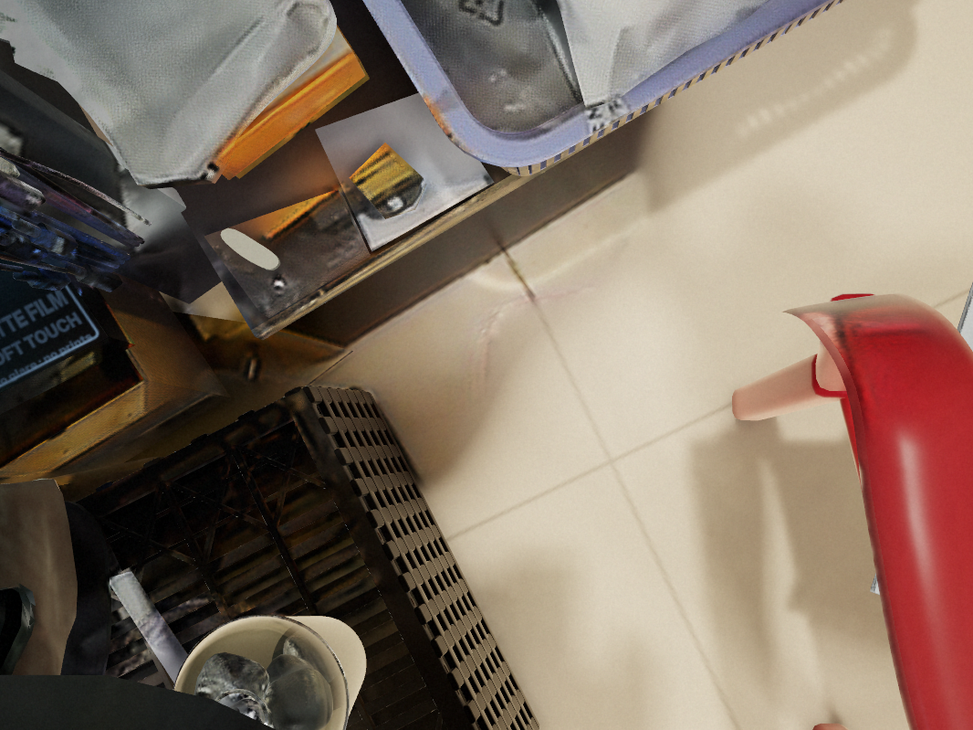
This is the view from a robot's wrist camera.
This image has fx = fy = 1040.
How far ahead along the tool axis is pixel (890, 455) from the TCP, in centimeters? Pixel (890, 455) is 23cm ahead.
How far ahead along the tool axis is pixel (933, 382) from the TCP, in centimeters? Pixel (933, 382) is 24cm ahead.
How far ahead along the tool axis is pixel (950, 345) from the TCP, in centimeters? Pixel (950, 345) is 26cm ahead.
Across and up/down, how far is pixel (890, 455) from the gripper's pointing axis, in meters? Move 0.10m to the right and 0.08m down.
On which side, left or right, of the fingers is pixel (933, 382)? Going by the photo, right.
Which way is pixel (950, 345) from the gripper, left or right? My answer: right.
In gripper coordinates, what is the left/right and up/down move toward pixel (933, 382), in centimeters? Shift 12cm to the right and 6cm down.
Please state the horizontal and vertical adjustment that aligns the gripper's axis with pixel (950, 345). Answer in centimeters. Go 13cm to the right and 5cm down.
